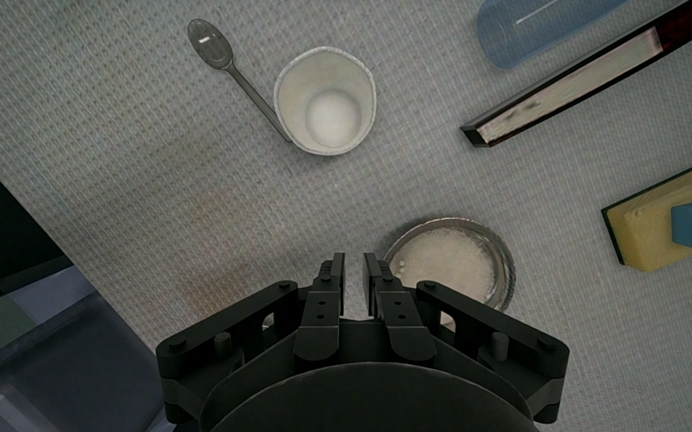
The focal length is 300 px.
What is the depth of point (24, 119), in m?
0.295
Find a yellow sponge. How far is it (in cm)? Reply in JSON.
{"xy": [636, 248], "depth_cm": 29.5}
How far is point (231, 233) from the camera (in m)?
0.321
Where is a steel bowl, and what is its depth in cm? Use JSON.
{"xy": [500, 289], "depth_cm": 29.8}
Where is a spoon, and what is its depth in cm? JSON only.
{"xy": [214, 55], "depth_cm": 28.0}
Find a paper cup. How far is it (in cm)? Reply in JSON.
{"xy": [335, 118], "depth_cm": 28.9}
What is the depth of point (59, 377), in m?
0.394
